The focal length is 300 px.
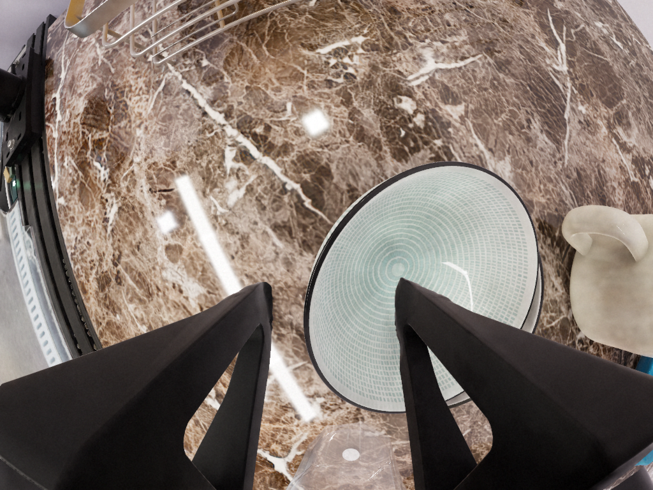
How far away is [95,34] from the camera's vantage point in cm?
23.1

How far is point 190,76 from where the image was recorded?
210 millimetres

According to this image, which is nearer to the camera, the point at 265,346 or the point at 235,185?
the point at 265,346

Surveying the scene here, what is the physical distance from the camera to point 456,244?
5.91 inches

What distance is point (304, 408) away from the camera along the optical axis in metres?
0.197

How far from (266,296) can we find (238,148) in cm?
14.9

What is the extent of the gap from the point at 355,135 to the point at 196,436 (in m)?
0.274

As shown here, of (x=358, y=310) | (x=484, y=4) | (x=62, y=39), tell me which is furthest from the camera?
(x=62, y=39)

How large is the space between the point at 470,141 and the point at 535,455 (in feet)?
0.666

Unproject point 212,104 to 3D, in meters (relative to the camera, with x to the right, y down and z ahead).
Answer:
(-0.089, -0.109, 0.207)

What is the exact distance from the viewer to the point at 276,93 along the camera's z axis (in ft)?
0.658

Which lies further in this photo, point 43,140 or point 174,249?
point 43,140

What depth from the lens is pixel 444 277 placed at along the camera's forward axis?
15.8 cm

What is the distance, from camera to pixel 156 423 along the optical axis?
0.026m

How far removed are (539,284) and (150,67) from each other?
342 millimetres

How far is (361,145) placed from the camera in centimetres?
19.3

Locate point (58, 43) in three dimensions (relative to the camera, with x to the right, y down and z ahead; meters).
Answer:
(-0.395, -0.297, 0.244)
